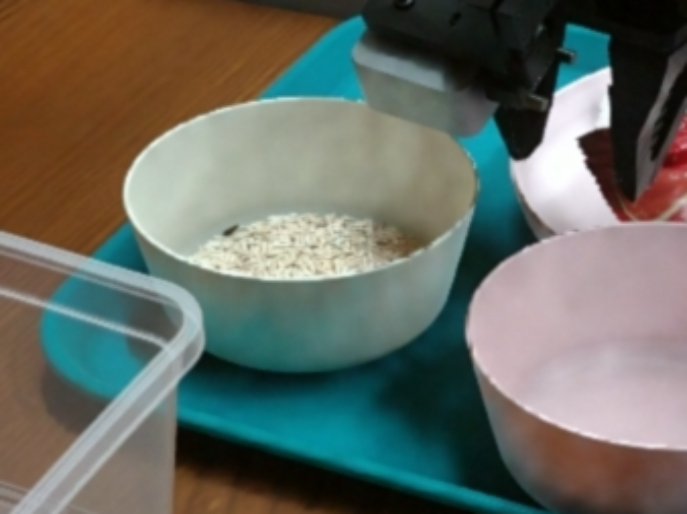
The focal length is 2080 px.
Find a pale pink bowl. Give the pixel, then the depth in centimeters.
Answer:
(675,423), 65.7 centimeters

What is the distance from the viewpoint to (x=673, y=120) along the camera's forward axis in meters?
0.685

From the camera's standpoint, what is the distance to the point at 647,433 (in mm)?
653

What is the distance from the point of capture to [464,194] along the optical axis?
2.327ft

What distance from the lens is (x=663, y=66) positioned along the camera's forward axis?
0.626 m

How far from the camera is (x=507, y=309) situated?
65.7 centimetres

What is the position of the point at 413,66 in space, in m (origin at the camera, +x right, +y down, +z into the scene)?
(0.020, -0.055, 0.605)

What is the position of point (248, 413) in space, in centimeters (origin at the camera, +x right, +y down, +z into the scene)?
(-3.1, 5.1, 67.2)

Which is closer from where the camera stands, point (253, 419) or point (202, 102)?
point (253, 419)

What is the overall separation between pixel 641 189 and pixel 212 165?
6.10 inches

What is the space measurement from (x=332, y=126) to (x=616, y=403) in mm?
155

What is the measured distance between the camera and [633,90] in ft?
2.113

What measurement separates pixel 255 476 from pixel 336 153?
149 millimetres

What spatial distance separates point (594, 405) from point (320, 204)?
146mm

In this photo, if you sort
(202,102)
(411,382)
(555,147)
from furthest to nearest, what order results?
(202,102)
(555,147)
(411,382)

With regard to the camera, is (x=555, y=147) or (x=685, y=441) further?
(x=555, y=147)

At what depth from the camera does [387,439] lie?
0.658 meters

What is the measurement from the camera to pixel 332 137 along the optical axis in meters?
0.751

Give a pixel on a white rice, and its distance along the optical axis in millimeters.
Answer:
[210, 252], 734 millimeters
